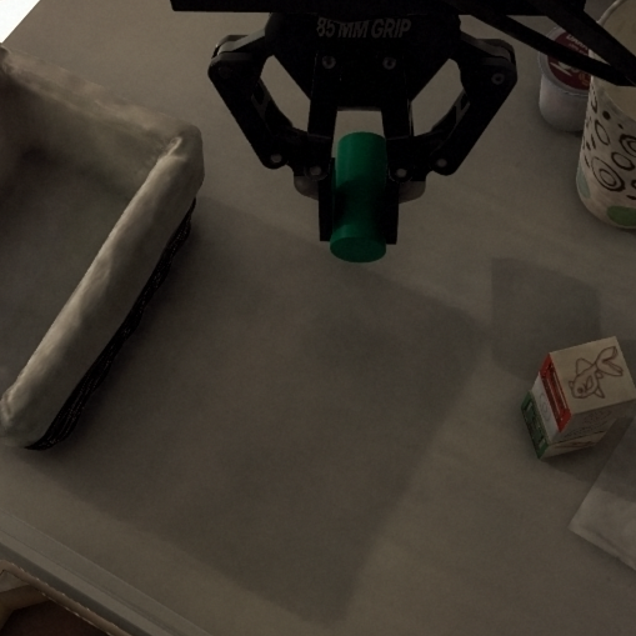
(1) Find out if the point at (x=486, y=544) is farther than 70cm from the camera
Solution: nope
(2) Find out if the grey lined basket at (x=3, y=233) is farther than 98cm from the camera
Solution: nope
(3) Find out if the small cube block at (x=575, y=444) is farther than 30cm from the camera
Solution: yep
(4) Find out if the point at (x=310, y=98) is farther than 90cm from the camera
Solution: nope
